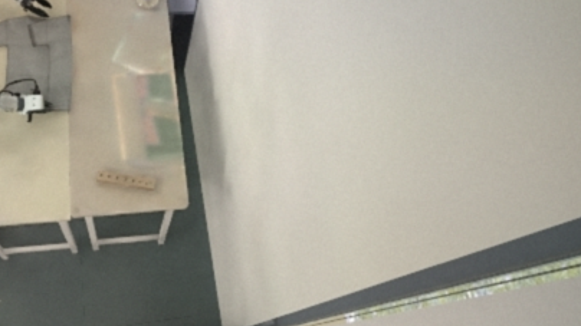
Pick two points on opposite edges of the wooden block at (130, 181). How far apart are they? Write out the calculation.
Real span ≈ 19.2 cm
Endpoints: (96, 176), (153, 185)
Span in the image = √((153 - 96)² + (185 - 176)²) = 58 px
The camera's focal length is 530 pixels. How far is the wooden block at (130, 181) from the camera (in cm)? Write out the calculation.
Depth = focal length · real span / span in the image = 530 · 19.2 / 58 = 175.4 cm
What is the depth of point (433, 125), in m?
0.741
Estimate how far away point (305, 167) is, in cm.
123.5
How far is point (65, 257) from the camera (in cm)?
242.3
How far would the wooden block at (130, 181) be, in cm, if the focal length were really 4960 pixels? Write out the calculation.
Depth = focal length · real span / span in the image = 4960 · 19.2 / 58 = 1641.9 cm
